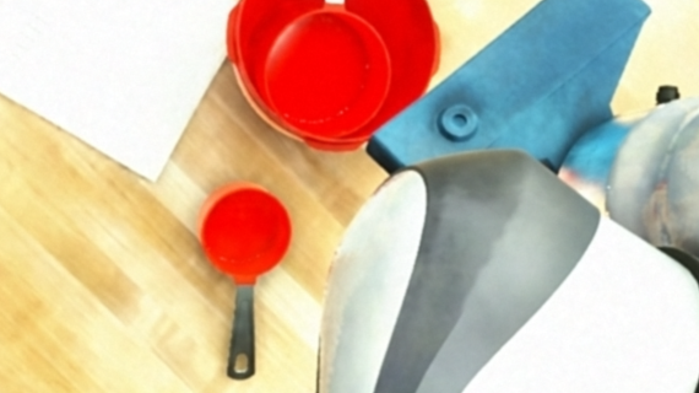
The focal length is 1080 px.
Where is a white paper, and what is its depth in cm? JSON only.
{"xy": [38, 20], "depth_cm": 75.2}
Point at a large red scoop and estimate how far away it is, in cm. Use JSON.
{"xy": [335, 62], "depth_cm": 77.2}
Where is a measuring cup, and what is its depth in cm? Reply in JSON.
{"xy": [250, 249], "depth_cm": 76.0}
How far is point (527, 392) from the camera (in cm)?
29.6
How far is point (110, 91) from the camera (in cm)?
75.7
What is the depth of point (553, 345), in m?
0.298
